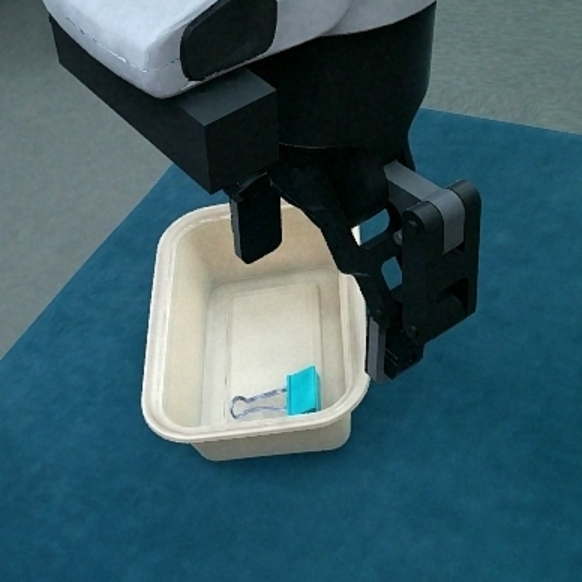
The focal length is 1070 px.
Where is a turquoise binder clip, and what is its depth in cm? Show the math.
Location: (305, 401)
Endpoints: (232, 399), (319, 388)
Size in the image = √((319 − 232)² + (399 − 388)²) = 88 px
Actual size ≈ 5.4 cm
Depth = focal length × actual size ÷ size in the image = 1070 × 5.4 ÷ 88 = 65.7 cm
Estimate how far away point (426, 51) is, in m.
0.347
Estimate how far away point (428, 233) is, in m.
0.344
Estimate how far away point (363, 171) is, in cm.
36.2
